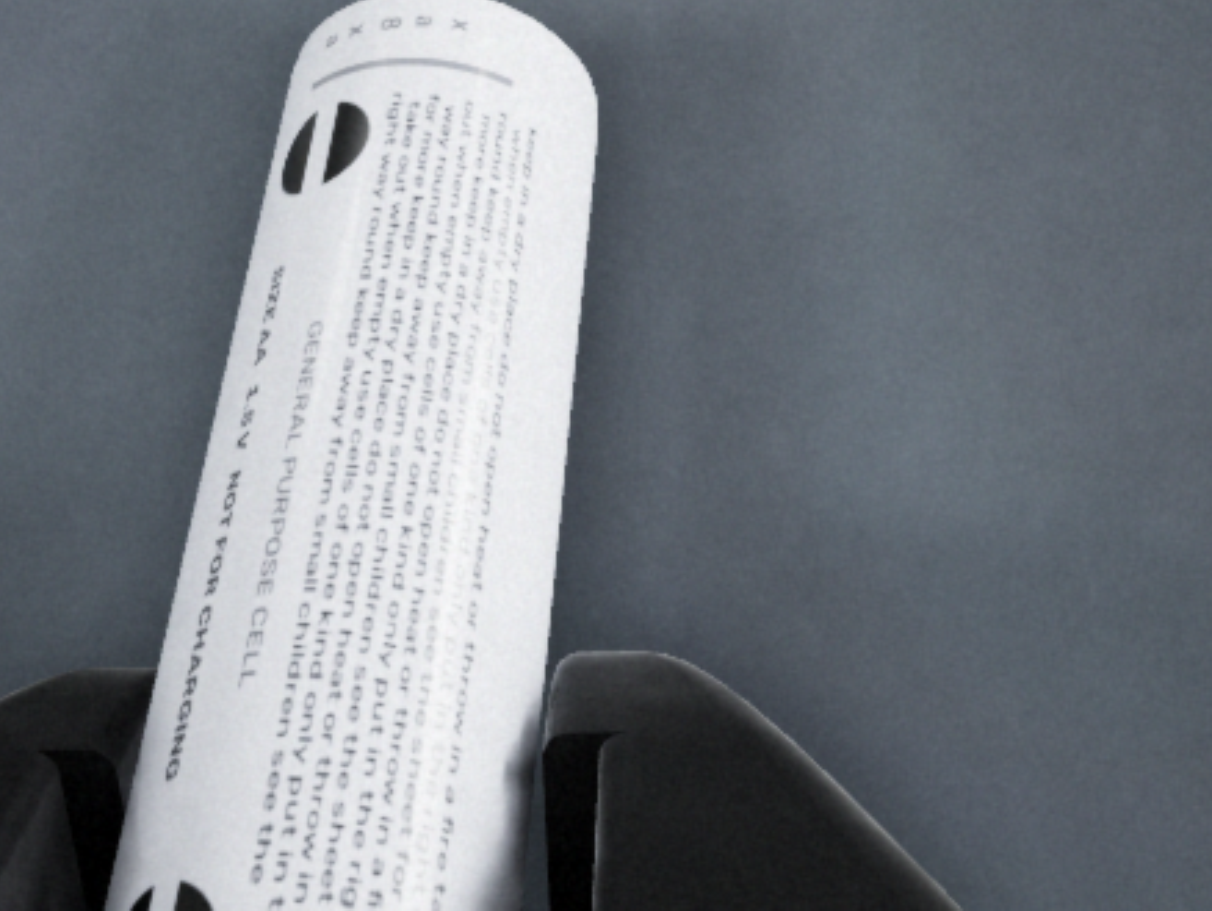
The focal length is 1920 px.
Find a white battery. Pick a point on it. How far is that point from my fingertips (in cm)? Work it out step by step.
Where the fingertips would meet: pixel (591, 690), depth: about 7.8 cm
White battery: pixel (308, 621), depth: about 6.6 cm
Forward = object depth - fingertip depth = 6.6 - 7.8 = -1.2 cm
Right of the fingertips: about -0.9 cm
Down from the fingertips: about -0.4 cm
Distance = sqrt(forward^2 + right^2 + down^2) = sqrt((-1.2)^2 + (-0.9)^2 + (-0.4)^2) = 1.6 cm
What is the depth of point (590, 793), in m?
0.068
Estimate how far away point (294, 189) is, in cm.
7.9
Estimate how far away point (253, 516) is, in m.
0.069
